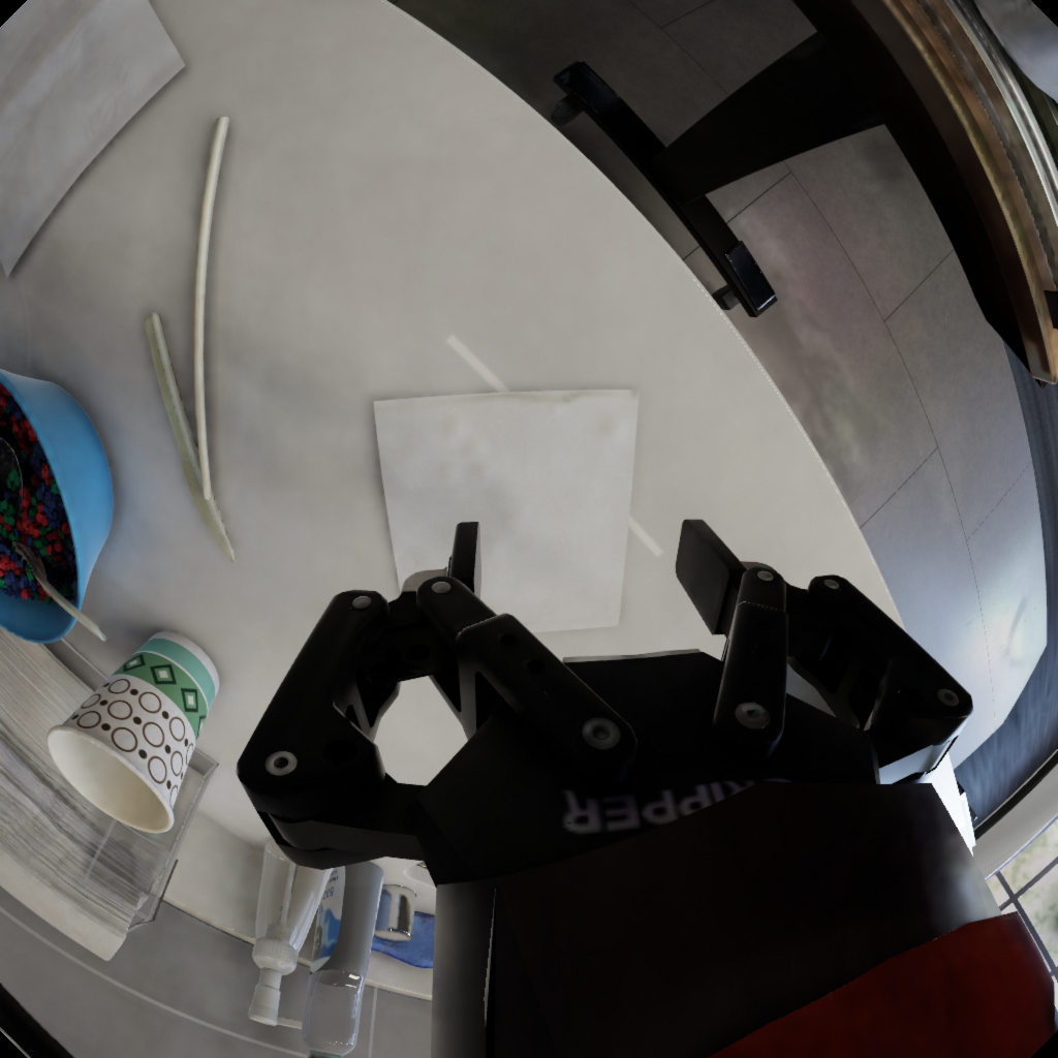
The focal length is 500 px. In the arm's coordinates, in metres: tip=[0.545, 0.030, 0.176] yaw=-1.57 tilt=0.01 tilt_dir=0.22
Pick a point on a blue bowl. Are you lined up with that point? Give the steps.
Blue bowl: pixel (54, 414)
Spot straight below the gripper: (554, 466)
Gap right in the image ~ -0.260 m
Gap up in the image ~ 0.051 m
Image right, in the arm's axes = (cos(yaw), sin(yaw)) = (cos(-1.57), sin(-1.57)) = (0.001, -1.000)
Image up, in the arm's axes = (-sin(yaw), cos(yaw)) = (1.000, 0.001)
Move = gap right * image right + gap up * image up = -0.260 * (0.001, -1.000) + 0.051 * (1.000, 0.001) = (0.051, 0.260) m
Goal = tip + move = (0.545, 0.030) + (0.051, 0.260) = (0.596, 0.290) m
Length of the move = sqrt(0.051**2 + 0.260**2) = 0.265 m
Lined up (within 0.02 m)? 0.265 >= 0.02, so no
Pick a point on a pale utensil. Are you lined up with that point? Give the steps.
Pale utensil: pixel (162, 360)
Spot straight below the gripper: (554, 466)
Gap right in the image ~ -0.204 m
Gap up in the image ~ 0.066 m
Image right, in the arm's axes = (cos(yaw), sin(yaw)) = (cos(-1.57), sin(-1.57)) = (0.001, -1.000)
Image up, in the arm's axes = (-sin(yaw), cos(yaw)) = (1.000, 0.001)
Move = gap right * image right + gap up * image up = -0.204 * (0.001, -1.000) + 0.066 * (1.000, 0.001) = (0.066, 0.204) m
Goal = tip + move = (0.545, 0.030) + (0.066, 0.204) = (0.611, 0.234) m
Length of the move = sqrt(0.066**2 + 0.204**2) = 0.214 m
Lined up (within 0.02 m)? 0.214 >= 0.02, so no
